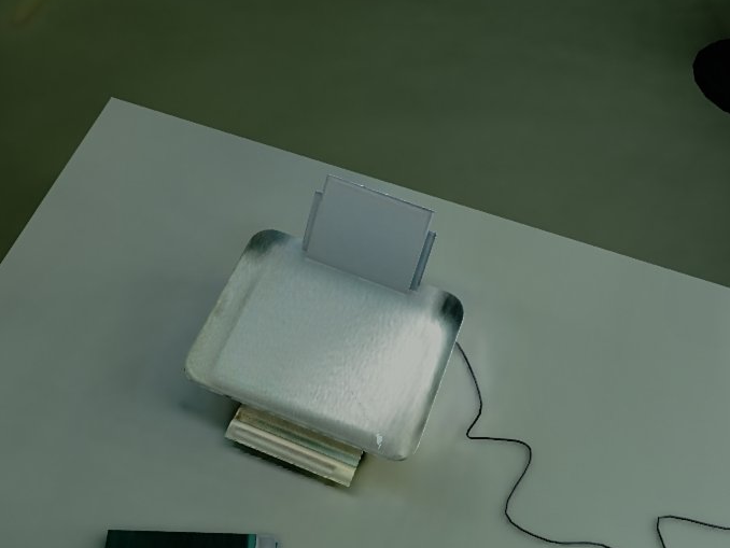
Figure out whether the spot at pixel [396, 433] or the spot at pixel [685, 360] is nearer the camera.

Going with the spot at pixel [396, 433].

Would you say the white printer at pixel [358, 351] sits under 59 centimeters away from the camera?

no

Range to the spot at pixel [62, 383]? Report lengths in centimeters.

That's 146 centimeters.

